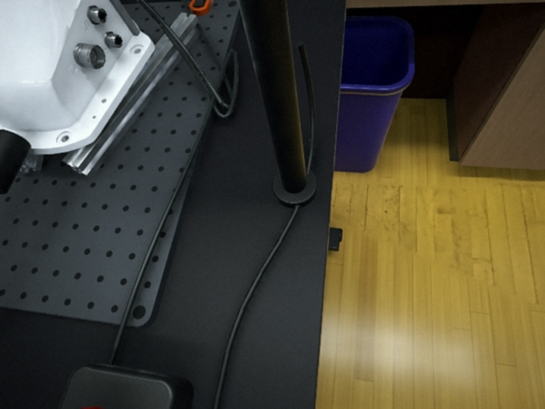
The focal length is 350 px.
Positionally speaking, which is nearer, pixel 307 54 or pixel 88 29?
pixel 88 29

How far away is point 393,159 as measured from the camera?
4.503 ft

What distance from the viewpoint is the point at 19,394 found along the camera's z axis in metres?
0.315

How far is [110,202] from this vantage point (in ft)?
1.244

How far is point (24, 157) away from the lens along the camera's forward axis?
0.347 m

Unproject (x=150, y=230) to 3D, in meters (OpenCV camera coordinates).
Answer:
(-0.124, 0.026, 0.356)

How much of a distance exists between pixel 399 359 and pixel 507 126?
0.758 metres

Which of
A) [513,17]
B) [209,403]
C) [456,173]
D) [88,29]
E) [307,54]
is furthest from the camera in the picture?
[456,173]

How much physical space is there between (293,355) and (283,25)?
24.8 cm

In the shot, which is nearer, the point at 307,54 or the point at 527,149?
the point at 307,54

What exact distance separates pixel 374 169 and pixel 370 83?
330mm

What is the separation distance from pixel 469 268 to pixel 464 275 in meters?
0.030

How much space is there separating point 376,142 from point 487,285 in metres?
0.579

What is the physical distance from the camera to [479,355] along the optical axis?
1042mm

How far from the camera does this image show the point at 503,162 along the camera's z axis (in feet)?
3.813

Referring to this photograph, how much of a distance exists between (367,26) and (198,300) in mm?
988

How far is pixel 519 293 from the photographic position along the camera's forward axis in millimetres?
1100

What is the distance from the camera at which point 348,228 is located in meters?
1.274

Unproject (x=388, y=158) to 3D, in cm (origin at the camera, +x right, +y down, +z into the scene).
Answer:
(45.9, -18.3, 137.9)

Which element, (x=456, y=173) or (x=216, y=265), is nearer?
(x=216, y=265)

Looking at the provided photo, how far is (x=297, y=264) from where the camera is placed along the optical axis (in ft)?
1.082

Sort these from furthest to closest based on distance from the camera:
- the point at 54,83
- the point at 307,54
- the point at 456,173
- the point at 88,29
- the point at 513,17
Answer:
the point at 456,173 > the point at 513,17 > the point at 307,54 > the point at 88,29 > the point at 54,83

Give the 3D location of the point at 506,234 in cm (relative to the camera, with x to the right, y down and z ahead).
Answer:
(79.2, 10.2, 118.5)
